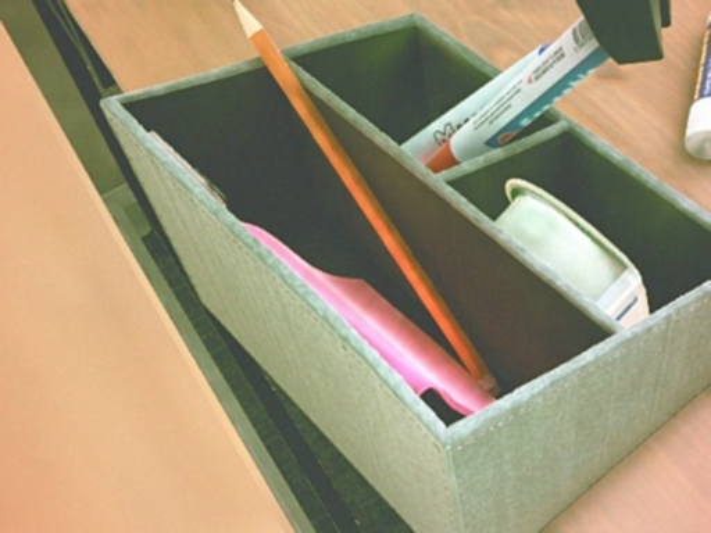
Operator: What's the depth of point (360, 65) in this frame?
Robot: 43.8 centimeters
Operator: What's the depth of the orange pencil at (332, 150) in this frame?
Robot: 40.0 centimeters
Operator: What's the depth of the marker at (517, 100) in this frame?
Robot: 37.6 centimeters
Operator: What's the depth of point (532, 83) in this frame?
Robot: 36.8 centimeters
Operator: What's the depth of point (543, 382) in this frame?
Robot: 29.4 centimeters
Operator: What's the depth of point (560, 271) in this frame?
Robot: 34.2 centimeters
